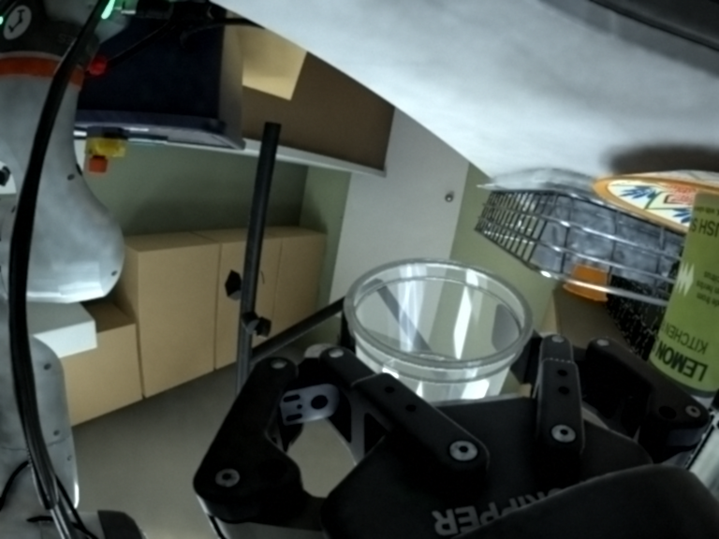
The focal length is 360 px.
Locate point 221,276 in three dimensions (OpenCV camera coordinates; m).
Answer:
(-0.775, 0.039, 1.924)

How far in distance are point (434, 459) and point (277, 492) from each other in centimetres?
3.3

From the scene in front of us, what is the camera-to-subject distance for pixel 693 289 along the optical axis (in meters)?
0.157

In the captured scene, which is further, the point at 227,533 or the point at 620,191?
the point at 620,191

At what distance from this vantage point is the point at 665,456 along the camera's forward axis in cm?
6.5

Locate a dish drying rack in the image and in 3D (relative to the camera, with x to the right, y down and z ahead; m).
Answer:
(568, 182), at (0.221, -0.092, 0.330)

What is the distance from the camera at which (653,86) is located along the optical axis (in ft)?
0.291

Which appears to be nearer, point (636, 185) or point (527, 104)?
point (527, 104)

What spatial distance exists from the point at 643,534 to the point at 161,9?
49.7cm

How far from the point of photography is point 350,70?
18.0 cm

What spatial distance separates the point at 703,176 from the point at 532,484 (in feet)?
0.629

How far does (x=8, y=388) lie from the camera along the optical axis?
0.206 m

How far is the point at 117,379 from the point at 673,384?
192.9 centimetres

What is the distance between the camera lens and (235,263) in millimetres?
1996

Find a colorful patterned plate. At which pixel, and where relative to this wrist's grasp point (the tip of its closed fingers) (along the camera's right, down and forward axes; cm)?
(673, 193), offset (23.2, -9.0, 4.8)

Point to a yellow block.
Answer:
[108,144]

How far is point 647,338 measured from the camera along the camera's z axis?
3.213 ft

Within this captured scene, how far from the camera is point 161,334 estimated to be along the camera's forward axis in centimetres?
163.7

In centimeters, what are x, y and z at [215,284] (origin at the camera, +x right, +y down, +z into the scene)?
(-80.1, 8.6, 190.2)

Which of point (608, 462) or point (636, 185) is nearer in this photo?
point (608, 462)
